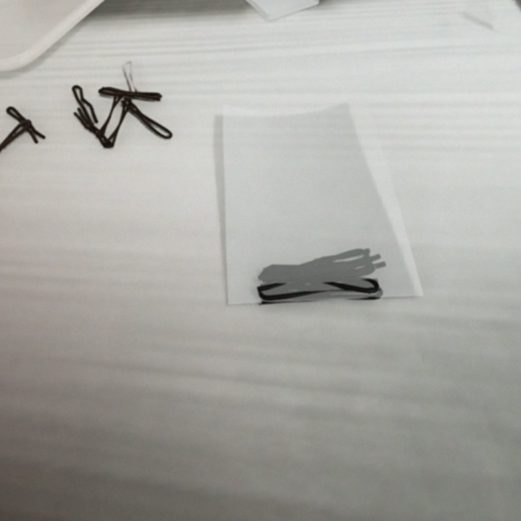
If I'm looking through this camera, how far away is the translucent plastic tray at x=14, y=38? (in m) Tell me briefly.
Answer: 0.322 m from the camera.
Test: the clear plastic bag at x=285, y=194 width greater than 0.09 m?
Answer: no
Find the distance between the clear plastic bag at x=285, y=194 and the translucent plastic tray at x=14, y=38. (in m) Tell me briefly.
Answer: approx 0.217 m
